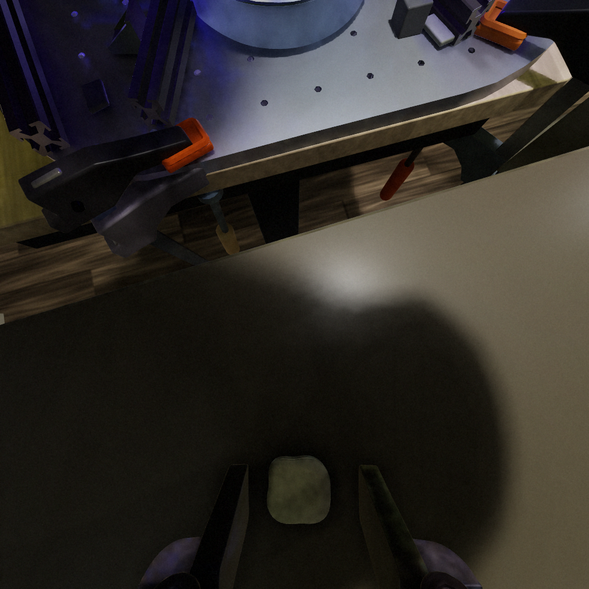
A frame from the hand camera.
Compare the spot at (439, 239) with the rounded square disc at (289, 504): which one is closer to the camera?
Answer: Closer: the rounded square disc at (289, 504)
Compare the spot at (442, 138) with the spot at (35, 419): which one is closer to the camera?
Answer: Closer: the spot at (35, 419)
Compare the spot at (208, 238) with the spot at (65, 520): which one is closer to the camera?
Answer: Closer: the spot at (65, 520)
